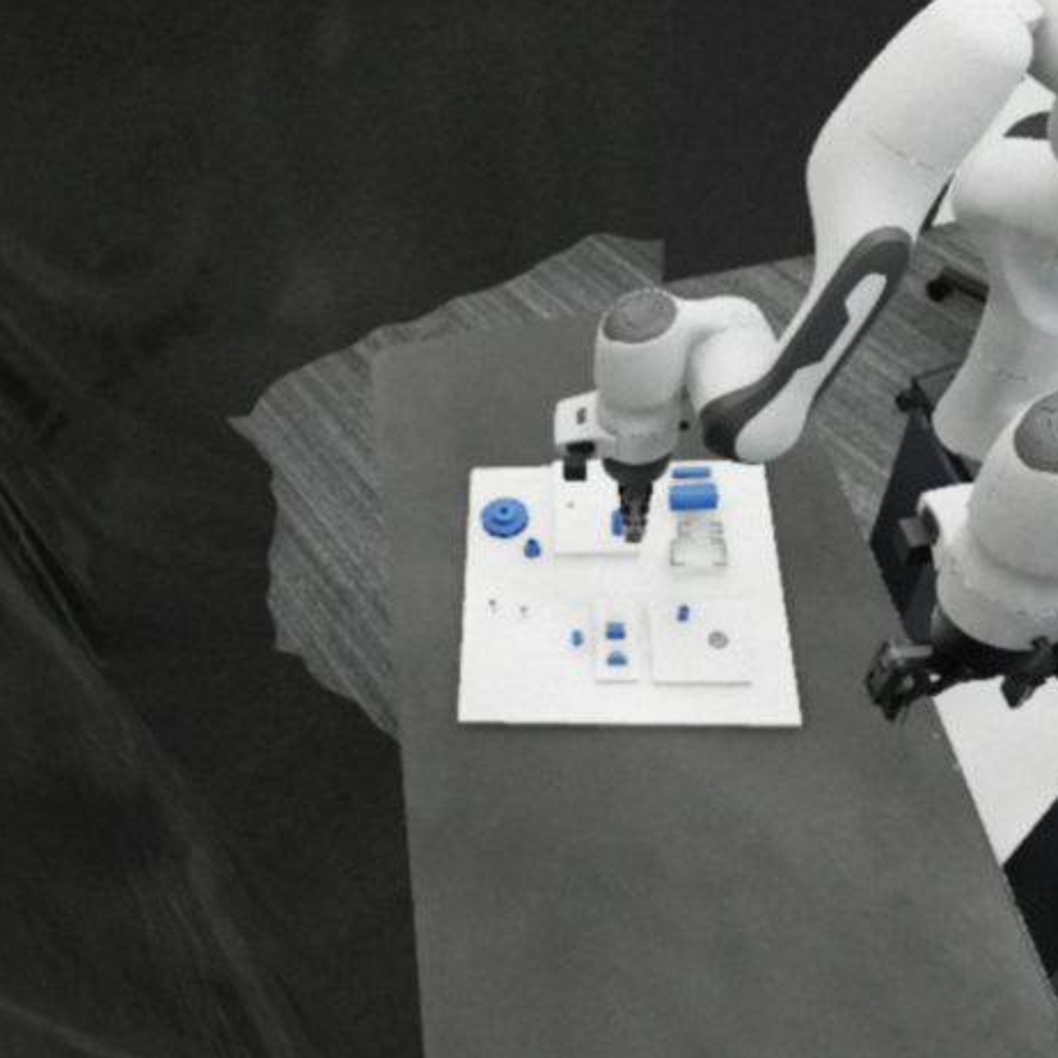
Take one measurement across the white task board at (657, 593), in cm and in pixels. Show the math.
Physical size ≈ 38.4 cm
Endpoints: (465, 593), (782, 593)
Size in the image = 782 - 465 = 317 px
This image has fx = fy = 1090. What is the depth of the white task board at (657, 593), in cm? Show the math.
Depth = focal length · physical size / size in the image = 1090 · 38.4 / 317 = 132.0 cm
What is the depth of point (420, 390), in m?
1.626
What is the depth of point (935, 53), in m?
0.838
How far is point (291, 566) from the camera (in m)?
2.407
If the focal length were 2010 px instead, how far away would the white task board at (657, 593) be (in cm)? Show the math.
Depth = focal length · physical size / size in the image = 2010 · 38.4 / 317 = 243.5 cm
